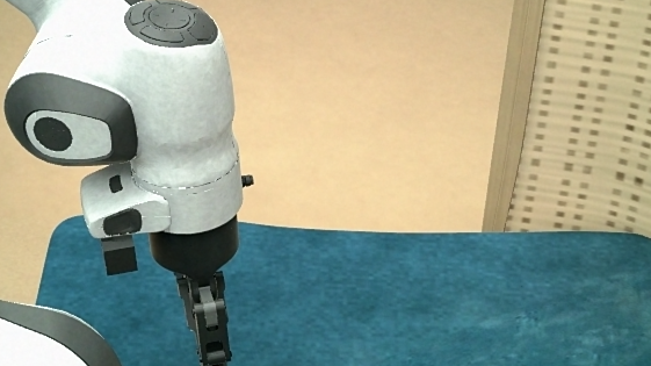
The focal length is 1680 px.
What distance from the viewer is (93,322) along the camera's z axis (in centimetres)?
181.0

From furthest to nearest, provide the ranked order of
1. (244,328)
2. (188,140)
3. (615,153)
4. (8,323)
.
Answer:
1. (615,153)
2. (244,328)
3. (188,140)
4. (8,323)

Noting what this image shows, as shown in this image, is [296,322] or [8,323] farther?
[296,322]

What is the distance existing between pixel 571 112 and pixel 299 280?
36.4 centimetres

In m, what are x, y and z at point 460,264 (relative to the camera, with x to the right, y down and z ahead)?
(0.154, 0.093, 1.923)

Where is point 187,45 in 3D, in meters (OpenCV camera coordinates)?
(-0.104, -0.103, 1.264)

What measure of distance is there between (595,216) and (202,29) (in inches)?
33.16

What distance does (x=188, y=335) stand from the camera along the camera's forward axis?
5.913ft

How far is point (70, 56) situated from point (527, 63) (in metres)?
0.730

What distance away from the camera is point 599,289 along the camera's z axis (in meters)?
1.900

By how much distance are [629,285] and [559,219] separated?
0.459 feet

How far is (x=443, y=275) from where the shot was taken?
6.249ft

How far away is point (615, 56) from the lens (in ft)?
6.113

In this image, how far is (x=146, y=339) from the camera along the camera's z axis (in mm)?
1793

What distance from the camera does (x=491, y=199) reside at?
2.009m

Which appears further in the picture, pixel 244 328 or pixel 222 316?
pixel 244 328

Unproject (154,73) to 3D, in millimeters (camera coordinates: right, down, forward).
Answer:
(-129, -82, 1268)

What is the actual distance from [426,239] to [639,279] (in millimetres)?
248

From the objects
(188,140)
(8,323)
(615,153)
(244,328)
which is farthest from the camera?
(615,153)

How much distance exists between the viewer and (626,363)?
71.08 inches

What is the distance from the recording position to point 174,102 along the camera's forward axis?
127.8 cm

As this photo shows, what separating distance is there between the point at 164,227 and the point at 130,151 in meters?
0.074

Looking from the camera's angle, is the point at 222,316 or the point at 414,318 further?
the point at 414,318
